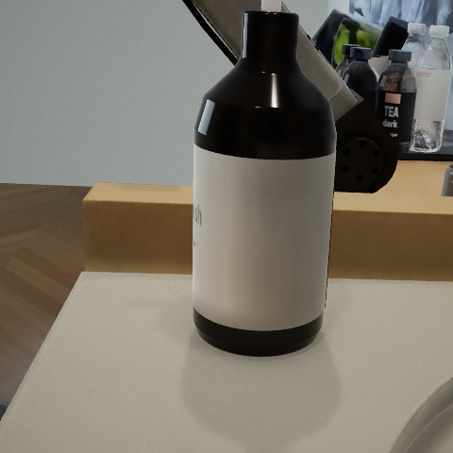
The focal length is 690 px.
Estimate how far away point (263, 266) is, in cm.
27.9
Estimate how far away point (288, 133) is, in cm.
26.5
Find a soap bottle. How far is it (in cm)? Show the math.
Pixel: (254, 241)
Endpoints: (193, 177), (334, 179)
Apparent size = sqrt((334 - 193)^2 + (179 - 177)^2) = 141 px
Actual size: about 5.8 cm
Distance = focal length * actual size / apparent size = 690 * 5.8 / 141 = 28.4 cm
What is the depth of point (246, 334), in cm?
28.8
